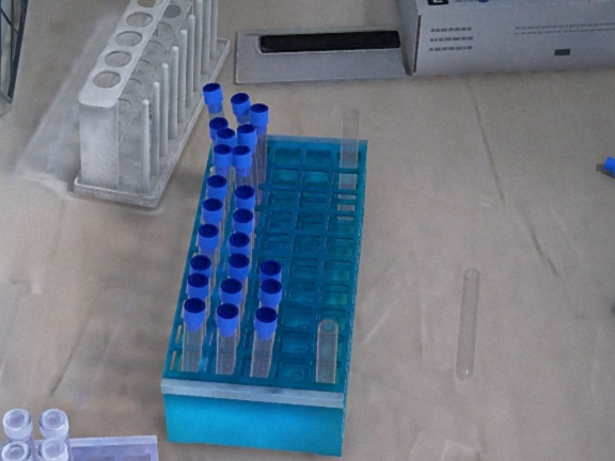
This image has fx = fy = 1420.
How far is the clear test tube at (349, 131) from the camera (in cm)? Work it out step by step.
Physical size ≈ 4.4 cm
Edge pixels: (348, 167), (351, 108)
Size in the image = √((351 − 348)² + (167 − 108)²) = 59 px
Depth = focal length × physical size / size in the image = 1420 × 4.4 / 59 = 105.9 cm
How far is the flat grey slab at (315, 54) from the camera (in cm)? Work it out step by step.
Physical size ≈ 13.9 cm
Edge pixels: (236, 57), (401, 52)
Size in the image = √((401 − 236)² + (57 − 52)²) = 165 px
Depth = focal length × physical size / size in the image = 1420 × 13.9 / 165 = 119.6 cm
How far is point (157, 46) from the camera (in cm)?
121.4
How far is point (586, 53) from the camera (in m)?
1.155
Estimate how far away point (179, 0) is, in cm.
117.8
